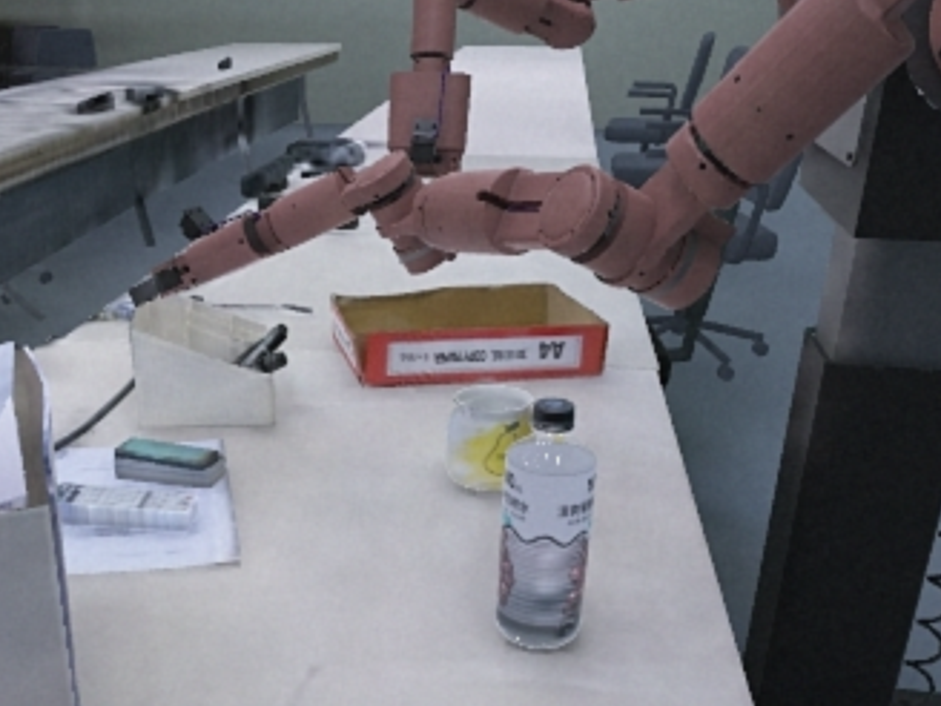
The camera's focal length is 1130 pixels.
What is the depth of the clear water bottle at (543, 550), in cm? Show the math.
Physical size ≈ 17.0 cm
Edges: (536, 648), (553, 433)
Apparent size = √((553 - 536)² + (648 - 433)²) = 216 px
Distance from the camera = focal length × physical size / apparent size = 1130 × 17.0 / 216 = 88.9 cm
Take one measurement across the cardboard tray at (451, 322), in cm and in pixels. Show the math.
Physical size ≈ 36.5 cm
Edges: (334, 341), (610, 326)
Apparent size = √((610 - 334)² + (341 - 326)²) = 276 px
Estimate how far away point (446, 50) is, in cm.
122.6
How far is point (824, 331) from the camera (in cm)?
117.2
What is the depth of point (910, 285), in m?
1.07
